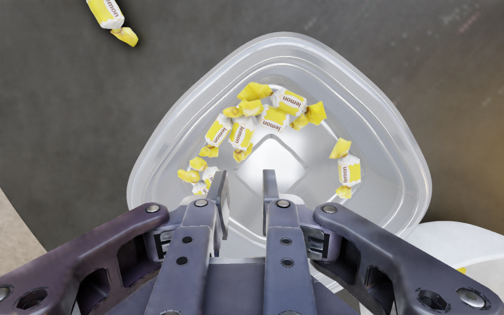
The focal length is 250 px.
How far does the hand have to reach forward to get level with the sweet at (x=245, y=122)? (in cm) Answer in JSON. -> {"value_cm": 4.2}
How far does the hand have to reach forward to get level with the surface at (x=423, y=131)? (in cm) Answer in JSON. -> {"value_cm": 6.2}
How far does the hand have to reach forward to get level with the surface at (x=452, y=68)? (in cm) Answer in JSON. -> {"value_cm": 6.1}
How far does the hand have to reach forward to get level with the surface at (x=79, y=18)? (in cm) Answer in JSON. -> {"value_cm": 5.7}
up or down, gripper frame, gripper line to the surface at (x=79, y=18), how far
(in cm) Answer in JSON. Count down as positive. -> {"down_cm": -9.9}
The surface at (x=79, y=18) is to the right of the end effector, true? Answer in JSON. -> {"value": false}
